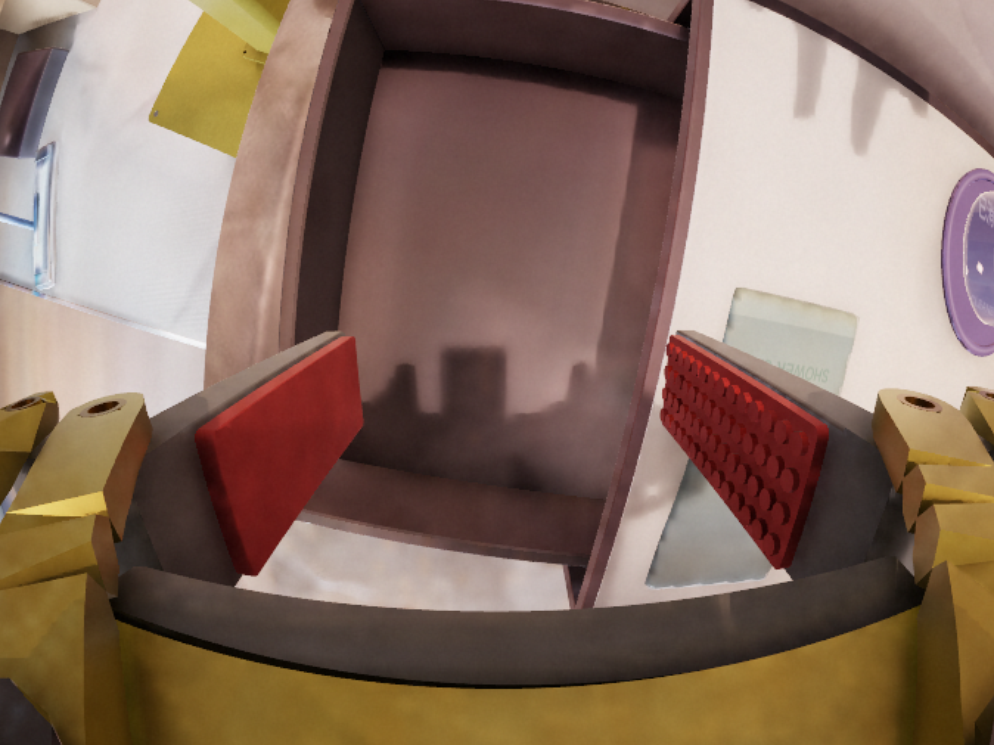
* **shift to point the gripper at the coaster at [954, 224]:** right by 18.6 centimetres and up by 5.6 centimetres
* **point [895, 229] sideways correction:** right by 14.6 centimetres
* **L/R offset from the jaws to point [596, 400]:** right by 4.3 centimetres
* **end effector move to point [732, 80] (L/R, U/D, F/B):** right by 7.1 centimetres, up by 8.8 centimetres and forward by 3.2 centimetres
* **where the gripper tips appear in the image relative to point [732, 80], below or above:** below
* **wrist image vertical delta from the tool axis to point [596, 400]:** down by 4.5 centimetres
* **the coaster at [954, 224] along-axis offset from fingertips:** 2.9 centimetres
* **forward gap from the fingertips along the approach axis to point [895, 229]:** 3.1 centimetres
